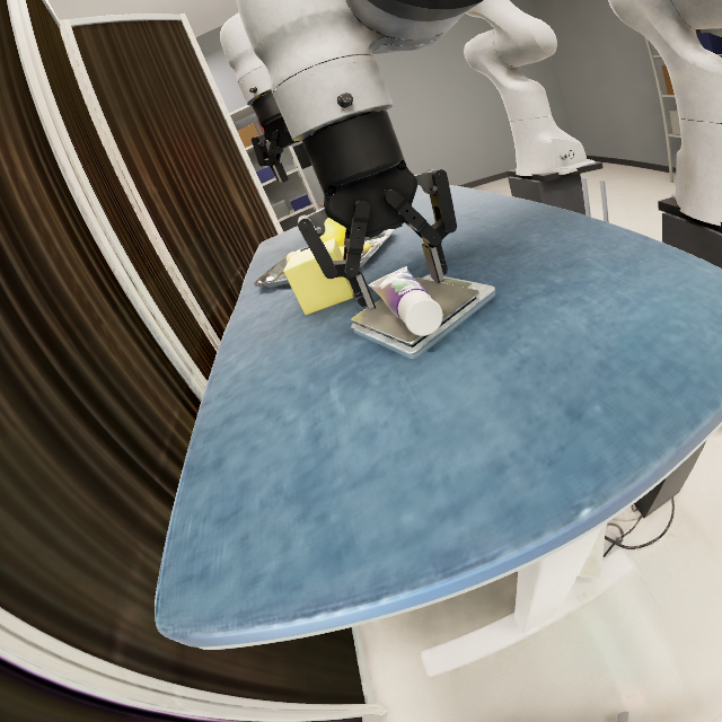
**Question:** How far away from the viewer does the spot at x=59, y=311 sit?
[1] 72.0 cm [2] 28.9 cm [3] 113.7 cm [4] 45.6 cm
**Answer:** [2] 28.9 cm

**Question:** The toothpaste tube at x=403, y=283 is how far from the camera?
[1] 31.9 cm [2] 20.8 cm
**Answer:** [1] 31.9 cm

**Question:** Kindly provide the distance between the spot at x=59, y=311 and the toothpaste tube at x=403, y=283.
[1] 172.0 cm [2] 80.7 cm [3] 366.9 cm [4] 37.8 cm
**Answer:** [4] 37.8 cm

